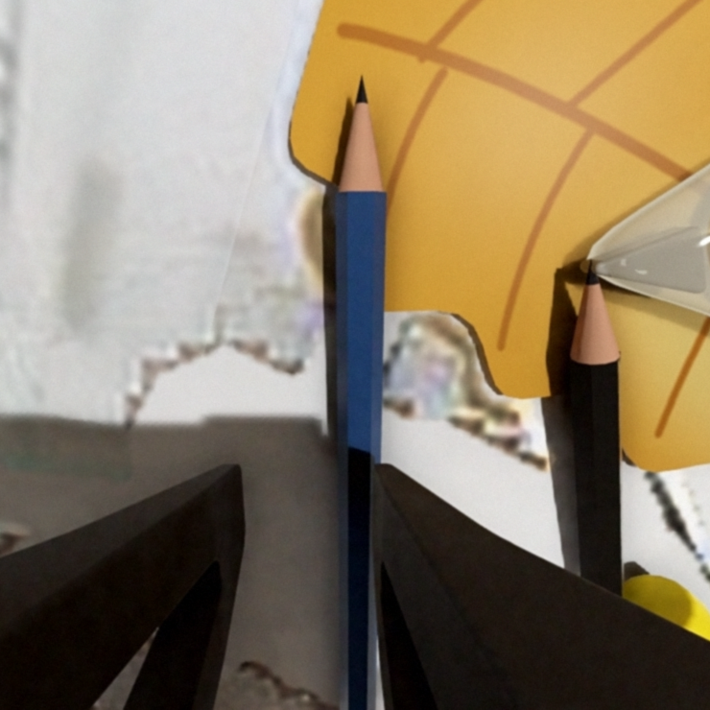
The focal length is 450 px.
Measure the gap from the fingertips to the spot at (18, 38). [mm] Don't use digits. Eighty-six millimetres.
how do i move the hand so it points straight at the spot at (228, 247), left/right and up/down
[mm] Don't use digits. Left by fourteen millimetres and up by thirty-nine millimetres.
How far past the fingertips, in the pointing direction, is the spot at (228, 247)? [mm] Don't use digits. Sixteen millimetres.
